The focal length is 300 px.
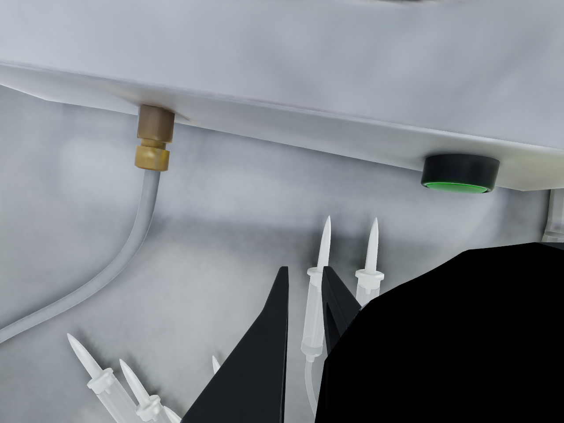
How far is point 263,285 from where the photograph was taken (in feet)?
0.57

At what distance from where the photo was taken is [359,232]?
17.0 centimetres

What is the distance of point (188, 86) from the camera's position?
89 mm

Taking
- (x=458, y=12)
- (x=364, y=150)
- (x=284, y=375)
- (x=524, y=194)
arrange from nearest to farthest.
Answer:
1. (x=458, y=12)
2. (x=284, y=375)
3. (x=364, y=150)
4. (x=524, y=194)

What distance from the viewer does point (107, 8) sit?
75mm

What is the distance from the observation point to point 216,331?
178 mm

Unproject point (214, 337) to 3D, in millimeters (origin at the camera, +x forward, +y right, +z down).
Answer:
(178, -40, 75)

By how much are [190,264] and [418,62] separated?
14.7 cm

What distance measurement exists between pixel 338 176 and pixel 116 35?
118 millimetres

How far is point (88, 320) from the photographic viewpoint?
0.584 ft

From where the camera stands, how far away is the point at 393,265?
0.17 metres

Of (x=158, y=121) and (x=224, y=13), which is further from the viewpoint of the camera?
(x=158, y=121)

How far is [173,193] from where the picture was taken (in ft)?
0.55

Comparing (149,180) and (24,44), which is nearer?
(24,44)

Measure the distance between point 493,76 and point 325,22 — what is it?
0.05m

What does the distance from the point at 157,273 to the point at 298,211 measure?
89mm

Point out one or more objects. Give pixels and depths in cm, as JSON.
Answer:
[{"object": "translucent hose", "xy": [22, 324], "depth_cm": 16.0}]

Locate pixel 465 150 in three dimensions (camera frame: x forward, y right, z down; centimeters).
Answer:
(11.2, 6.9, -2.3)
